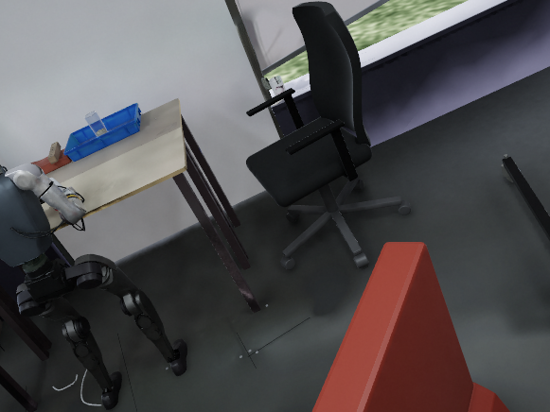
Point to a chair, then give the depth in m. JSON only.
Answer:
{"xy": [333, 88], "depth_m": 2.544}

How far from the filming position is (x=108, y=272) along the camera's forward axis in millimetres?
2168

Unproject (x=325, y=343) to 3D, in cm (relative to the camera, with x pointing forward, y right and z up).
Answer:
(225.6, 19.3, -52.9)

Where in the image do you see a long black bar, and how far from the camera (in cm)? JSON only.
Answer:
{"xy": [523, 184], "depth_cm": 234.2}

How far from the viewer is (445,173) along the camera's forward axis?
2827 millimetres

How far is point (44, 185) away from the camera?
74.28 inches

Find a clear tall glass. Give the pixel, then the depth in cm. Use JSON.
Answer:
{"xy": [93, 117], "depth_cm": 266.8}

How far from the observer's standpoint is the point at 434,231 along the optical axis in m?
2.525

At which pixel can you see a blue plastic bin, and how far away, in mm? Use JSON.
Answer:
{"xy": [77, 141], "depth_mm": 2824}

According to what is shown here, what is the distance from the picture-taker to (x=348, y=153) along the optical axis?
231.5 cm

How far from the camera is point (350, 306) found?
2361 mm

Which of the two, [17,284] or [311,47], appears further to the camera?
[17,284]

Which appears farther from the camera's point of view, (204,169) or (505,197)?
(204,169)

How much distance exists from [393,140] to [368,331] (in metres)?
2.170

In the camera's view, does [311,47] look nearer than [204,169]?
Yes

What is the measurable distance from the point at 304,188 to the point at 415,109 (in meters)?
1.182

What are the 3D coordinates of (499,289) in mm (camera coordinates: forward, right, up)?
(2133, 814, -304)

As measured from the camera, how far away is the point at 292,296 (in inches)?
100.34

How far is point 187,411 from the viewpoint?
2.254 metres

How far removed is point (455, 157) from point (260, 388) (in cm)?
149.7

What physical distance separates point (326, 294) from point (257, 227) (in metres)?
0.746
